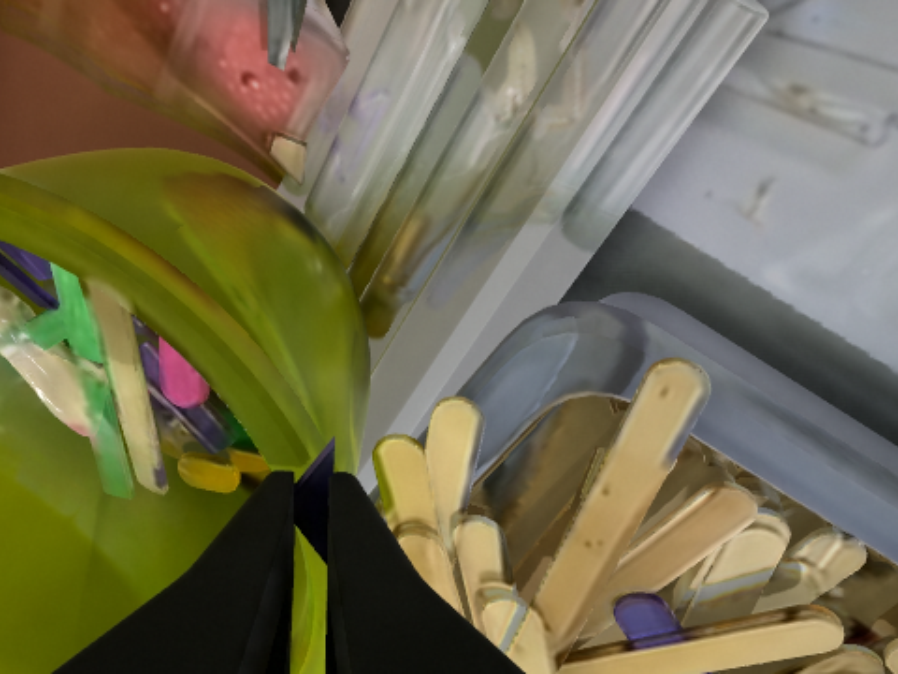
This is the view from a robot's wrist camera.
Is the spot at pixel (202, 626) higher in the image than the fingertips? No.
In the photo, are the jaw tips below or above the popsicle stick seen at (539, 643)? The jaw tips appear above the popsicle stick seen at (539, 643) in the photo.
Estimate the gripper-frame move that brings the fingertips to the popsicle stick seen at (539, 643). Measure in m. Should be 0.040 m to the right, 0.050 m down and 0.025 m forward.
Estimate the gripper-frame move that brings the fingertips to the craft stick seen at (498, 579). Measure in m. Should be 0.033 m to the right, 0.043 m down and 0.033 m forward.
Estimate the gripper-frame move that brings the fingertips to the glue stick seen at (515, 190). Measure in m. Should be 0.038 m to the right, 0.015 m up and 0.079 m forward.
